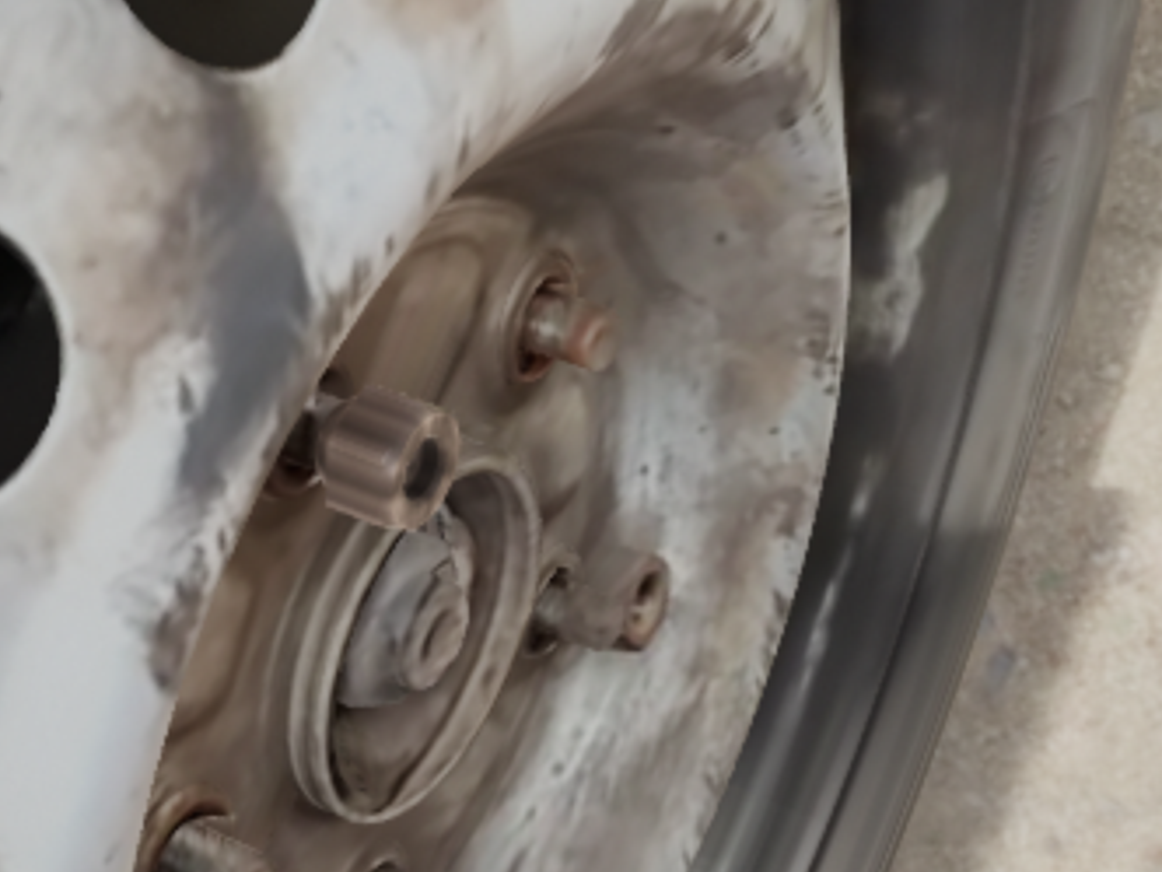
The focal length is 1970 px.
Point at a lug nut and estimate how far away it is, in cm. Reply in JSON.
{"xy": [393, 457], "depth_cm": 28.5}
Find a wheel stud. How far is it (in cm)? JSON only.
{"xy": [211, 859], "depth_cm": 30.5}
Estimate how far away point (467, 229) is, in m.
0.330
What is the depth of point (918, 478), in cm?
53.6
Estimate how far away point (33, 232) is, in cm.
21.1
